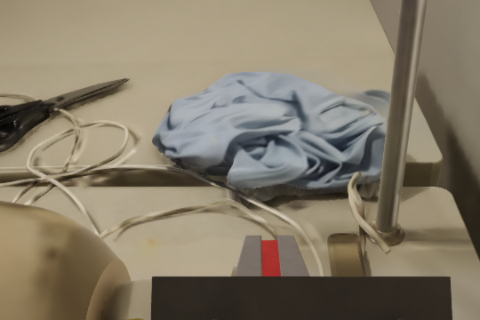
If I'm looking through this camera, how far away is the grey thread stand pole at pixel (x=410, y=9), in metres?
~0.427m
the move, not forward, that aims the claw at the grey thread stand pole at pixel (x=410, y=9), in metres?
0.098m right and 0.070m up
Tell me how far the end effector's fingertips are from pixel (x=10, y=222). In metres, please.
~0.077m
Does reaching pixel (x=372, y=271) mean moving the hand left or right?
Right
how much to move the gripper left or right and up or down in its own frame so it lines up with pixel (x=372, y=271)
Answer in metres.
0.086m right and 0.129m down
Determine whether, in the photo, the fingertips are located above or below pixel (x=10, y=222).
Below
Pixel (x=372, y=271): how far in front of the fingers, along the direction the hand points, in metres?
~0.294m
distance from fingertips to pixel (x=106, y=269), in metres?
~0.056m
